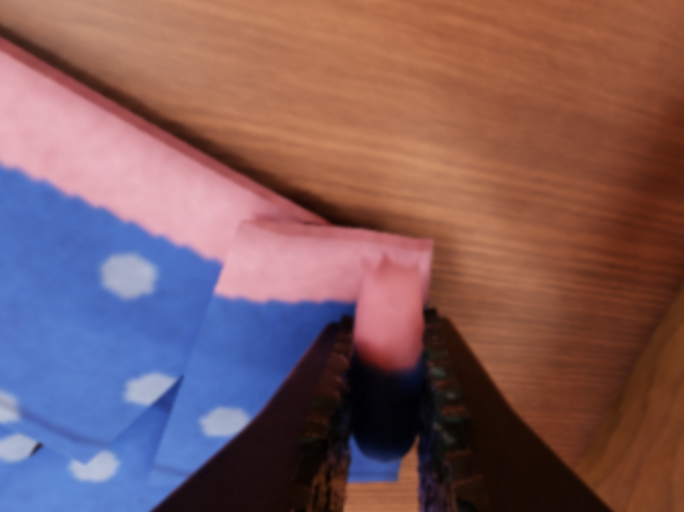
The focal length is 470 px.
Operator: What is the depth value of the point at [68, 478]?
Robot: 11.6 cm.
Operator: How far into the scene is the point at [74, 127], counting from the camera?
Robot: 7.8 cm.
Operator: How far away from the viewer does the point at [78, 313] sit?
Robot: 9.2 cm.
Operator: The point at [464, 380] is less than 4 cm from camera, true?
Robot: Nope.
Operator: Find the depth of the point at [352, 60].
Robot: 8.2 cm.
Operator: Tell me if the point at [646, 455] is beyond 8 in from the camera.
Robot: Nope.
